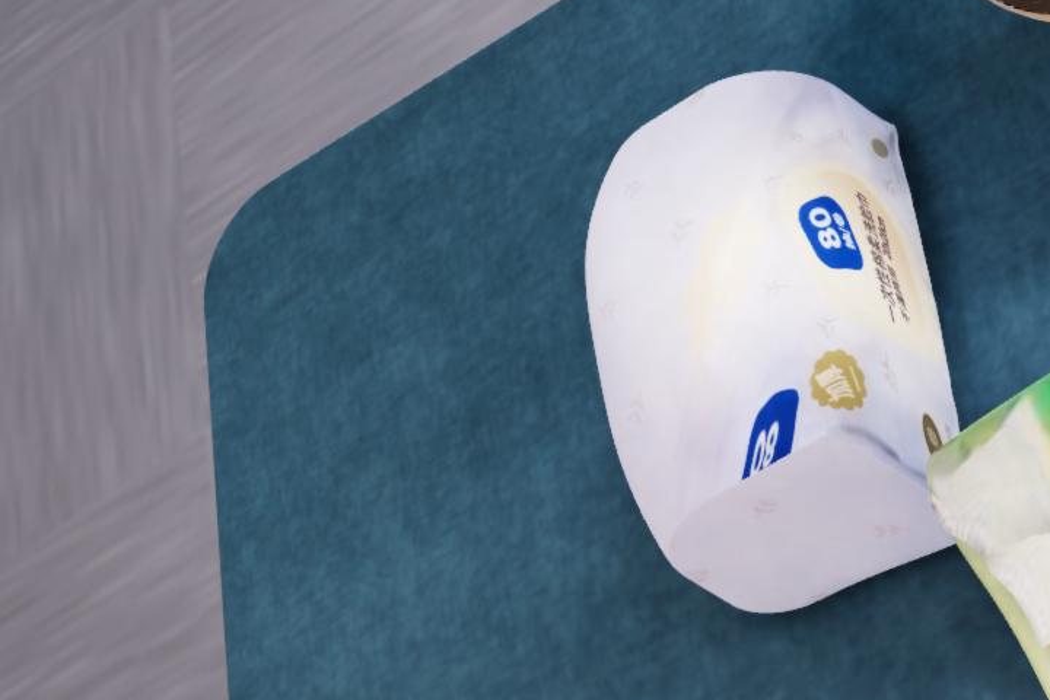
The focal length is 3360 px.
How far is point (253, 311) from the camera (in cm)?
164.9
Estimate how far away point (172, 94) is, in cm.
308.4
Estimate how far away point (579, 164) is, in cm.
154.5
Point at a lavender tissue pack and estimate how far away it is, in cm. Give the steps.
Position in the image: (802, 242)
Endpoints: (709, 84), (825, 597)
Span in the image = √((825 − 709)² + (597 − 84)²) = 526 px
True span ≈ 21.5 cm
Distance = focal length × true span / span in the image = 3360 × 21.5 / 526 = 137.3 cm
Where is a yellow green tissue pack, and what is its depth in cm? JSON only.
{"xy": [1044, 508], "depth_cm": 122.6}
